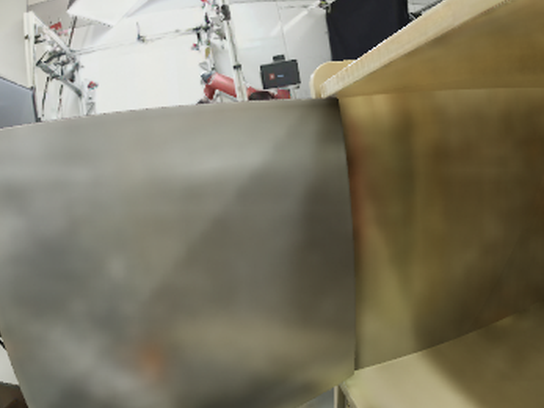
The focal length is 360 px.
what is distance of the grey door located at <212, 234> to the camera
0.217 m
Could you work out the distance between the grey door located at <212, 234> and the surface at <148, 239>?
0.041 m
The surface at <513, 203> is how far from the surface at <447, 7>?
0.301 m
Which one is more distant from the lens: the surface at <237, 283> or the surface at <447, 7>?
The surface at <237, 283>
Depth comparison between the surface at <232, 112> and the surface at <58, 261>: which is farther?
The surface at <232, 112>
Find the distance between the surface at <35, 336> and the camera.
0.159 m
